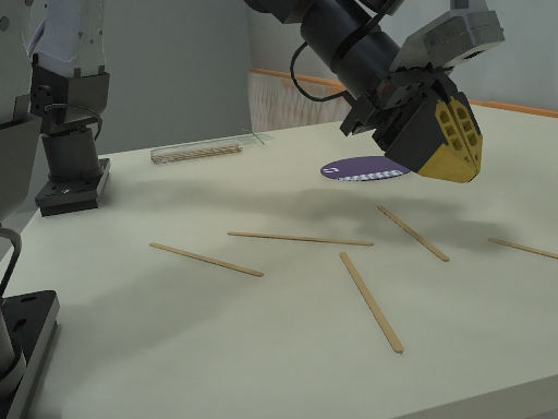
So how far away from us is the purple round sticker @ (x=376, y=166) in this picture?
approx. 649 millimeters
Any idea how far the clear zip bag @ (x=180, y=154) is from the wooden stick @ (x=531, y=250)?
approx. 565 millimeters
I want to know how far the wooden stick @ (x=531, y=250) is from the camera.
approx. 377 millimeters
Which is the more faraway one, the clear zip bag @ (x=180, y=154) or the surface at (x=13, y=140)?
the clear zip bag @ (x=180, y=154)
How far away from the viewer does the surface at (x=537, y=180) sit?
approx. 536 millimeters
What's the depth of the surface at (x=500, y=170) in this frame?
approx. 584 millimeters
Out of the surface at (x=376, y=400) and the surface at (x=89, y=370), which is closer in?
the surface at (x=376, y=400)
